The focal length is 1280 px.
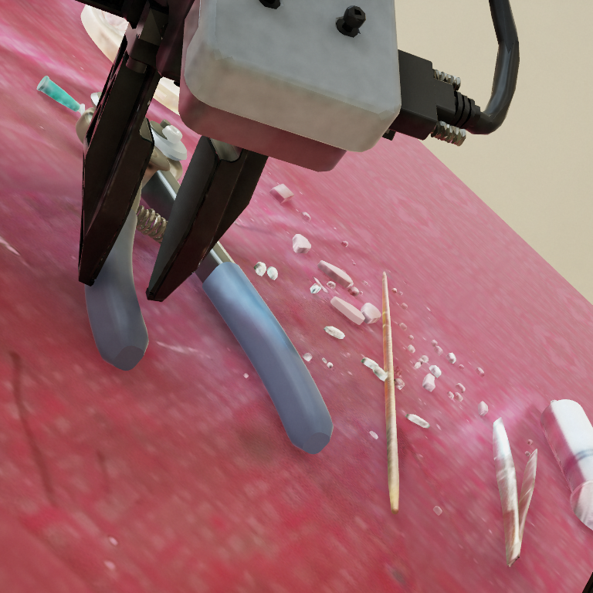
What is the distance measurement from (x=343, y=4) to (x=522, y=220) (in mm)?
1323

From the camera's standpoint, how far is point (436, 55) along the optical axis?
1.59 m

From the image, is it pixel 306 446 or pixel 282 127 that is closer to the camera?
pixel 282 127

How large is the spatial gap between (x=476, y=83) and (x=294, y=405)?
122.7 cm

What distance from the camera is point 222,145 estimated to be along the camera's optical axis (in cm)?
38.0

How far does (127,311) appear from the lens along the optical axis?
0.37 metres

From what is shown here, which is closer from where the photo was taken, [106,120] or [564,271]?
[106,120]

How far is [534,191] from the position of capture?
1587mm

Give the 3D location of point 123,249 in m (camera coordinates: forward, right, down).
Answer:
(0.401, -0.054, -0.015)

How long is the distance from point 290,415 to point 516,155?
122.2cm

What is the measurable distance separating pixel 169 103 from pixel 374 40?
323 millimetres

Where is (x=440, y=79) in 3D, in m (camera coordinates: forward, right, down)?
(0.320, 0.036, -0.054)

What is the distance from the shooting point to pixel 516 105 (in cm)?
157.4

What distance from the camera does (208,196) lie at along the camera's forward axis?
1.213ft

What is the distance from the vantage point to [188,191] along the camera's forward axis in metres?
0.39

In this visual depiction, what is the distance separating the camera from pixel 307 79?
0.28m

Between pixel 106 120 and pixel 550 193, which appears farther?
pixel 550 193

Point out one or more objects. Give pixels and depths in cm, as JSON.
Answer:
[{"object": "wooden skewer", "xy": [390, 425], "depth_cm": 47.9}, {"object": "metal tweezers", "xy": [509, 489], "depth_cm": 51.0}, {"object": "pliers", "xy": [219, 287], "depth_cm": 45.3}, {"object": "pale pink slab", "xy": [336, 272], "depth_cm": 58.4}]
